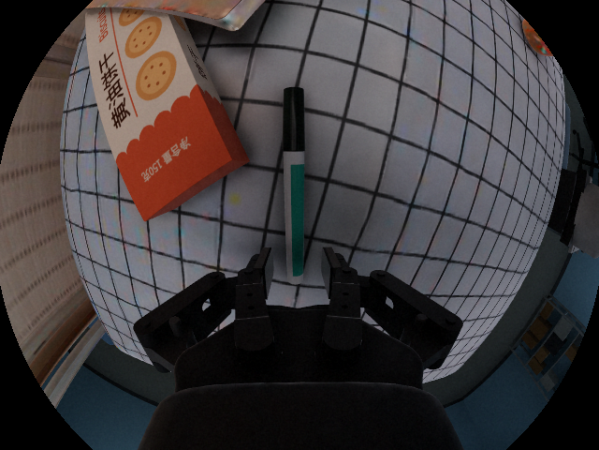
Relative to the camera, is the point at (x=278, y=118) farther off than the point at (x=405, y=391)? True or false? true
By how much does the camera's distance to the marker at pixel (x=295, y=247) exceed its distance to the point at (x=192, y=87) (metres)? 0.068
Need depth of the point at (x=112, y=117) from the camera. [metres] 0.087
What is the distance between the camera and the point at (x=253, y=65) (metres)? 0.119
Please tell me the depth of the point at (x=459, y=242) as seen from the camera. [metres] 0.175
